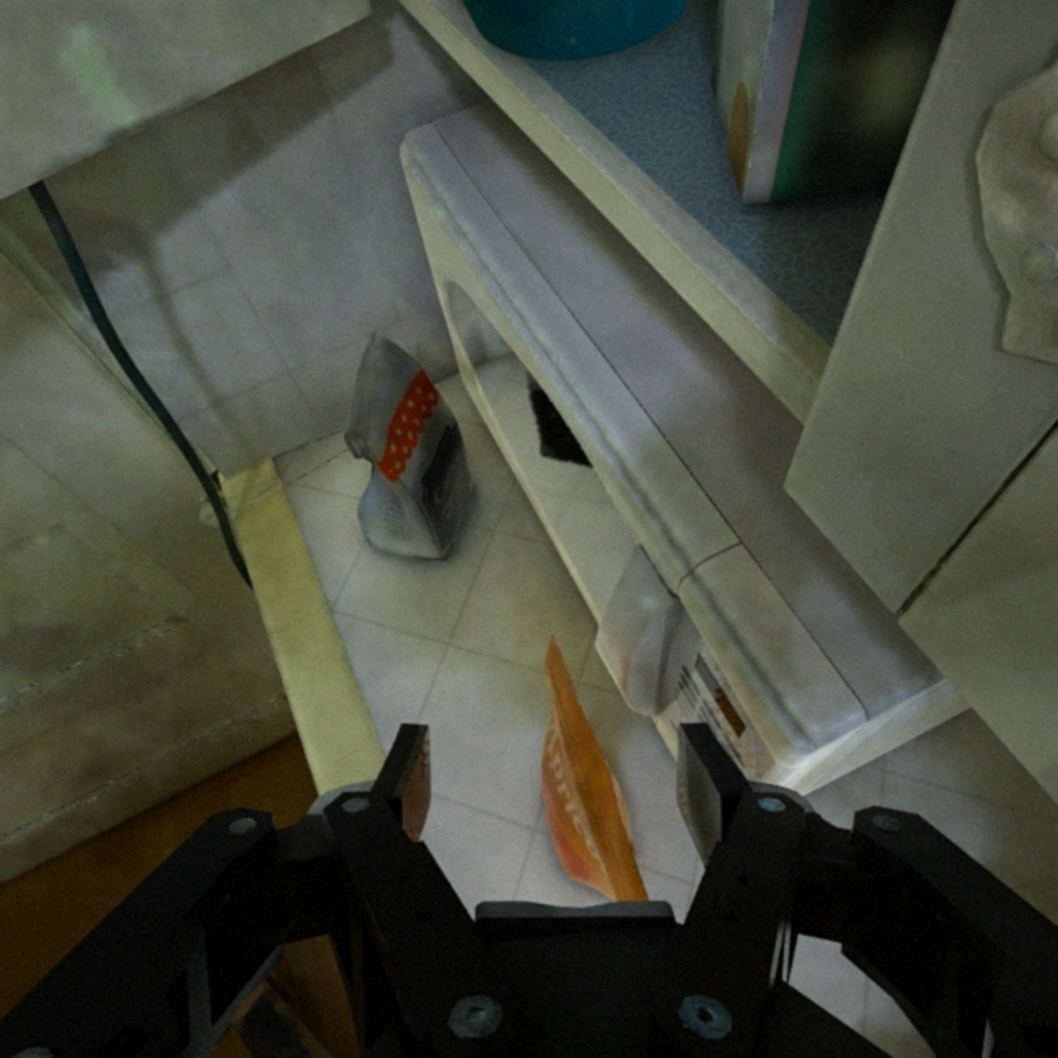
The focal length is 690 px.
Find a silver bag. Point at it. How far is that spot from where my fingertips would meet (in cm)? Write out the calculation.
Where the fingertips would meet: pixel (551, 746), depth ≈ 18.0 cm
Silver bag: pixel (387, 391), depth ≈ 48.6 cm
Ahead = object depth - fingertip depth = 48.6 - 18.0 = 30.6 cm
Right of the fingertips ≈ -10.5 cm
Down from the fingertips ≈ -15.2 cm
Total distance = sqrt(ahead^2 + right^2 + down^2) = sqrt(30.6^2 + (-10.5)^2 + (-15.2)^2) = 35.7 cm
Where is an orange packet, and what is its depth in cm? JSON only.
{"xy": [575, 828], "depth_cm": 39.6}
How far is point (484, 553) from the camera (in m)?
0.593
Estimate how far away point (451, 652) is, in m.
0.550
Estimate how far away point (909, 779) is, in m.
0.467
